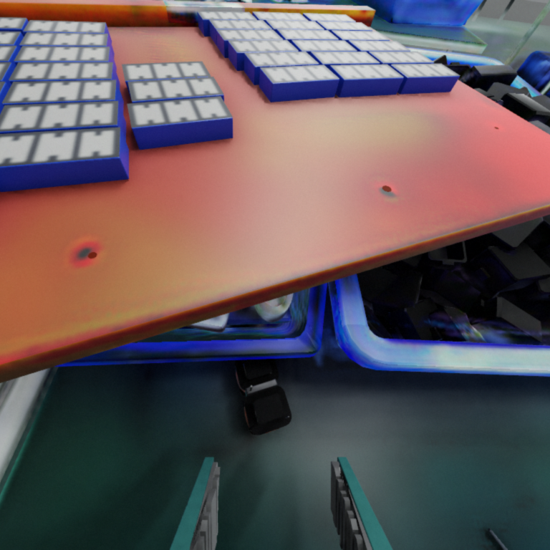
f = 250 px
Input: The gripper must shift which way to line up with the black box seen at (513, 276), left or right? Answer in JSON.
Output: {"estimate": "right"}
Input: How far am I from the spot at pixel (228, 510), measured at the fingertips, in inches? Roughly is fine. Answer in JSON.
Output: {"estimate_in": 3}
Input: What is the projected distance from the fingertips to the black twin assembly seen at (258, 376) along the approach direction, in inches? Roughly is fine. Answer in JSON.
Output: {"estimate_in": 2}
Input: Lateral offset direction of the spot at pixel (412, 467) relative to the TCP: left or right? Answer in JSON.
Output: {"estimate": "right"}
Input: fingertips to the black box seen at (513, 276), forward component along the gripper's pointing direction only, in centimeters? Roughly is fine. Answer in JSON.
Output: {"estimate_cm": 8}
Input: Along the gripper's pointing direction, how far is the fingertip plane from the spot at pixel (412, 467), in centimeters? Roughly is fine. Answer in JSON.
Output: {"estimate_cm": 7}
